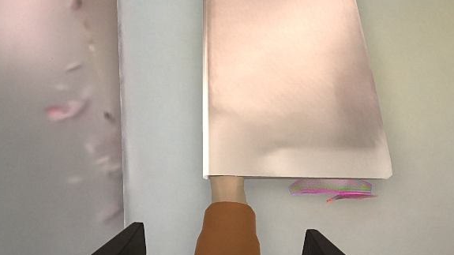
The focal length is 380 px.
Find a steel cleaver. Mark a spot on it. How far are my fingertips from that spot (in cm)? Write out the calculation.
Where the fingertips would meet: at (224, 241), depth ≈ 11.5 cm
Steel cleaver: at (275, 13), depth ≈ 20.9 cm
Ahead = object depth - fingertip depth = 20.9 - 11.5 = 9.4 cm
Right of the fingertips ≈ 2.9 cm
Down from the fingertips ≈ -10.4 cm
Straight-line distance = sqrt(ahead^2 + right^2 + down^2) = sqrt(9.4^2 + 2.9^2 + (-10.4)^2) = 14.3 cm
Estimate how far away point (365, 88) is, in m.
0.19
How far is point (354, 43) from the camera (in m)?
0.20
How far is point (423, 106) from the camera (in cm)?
19.8
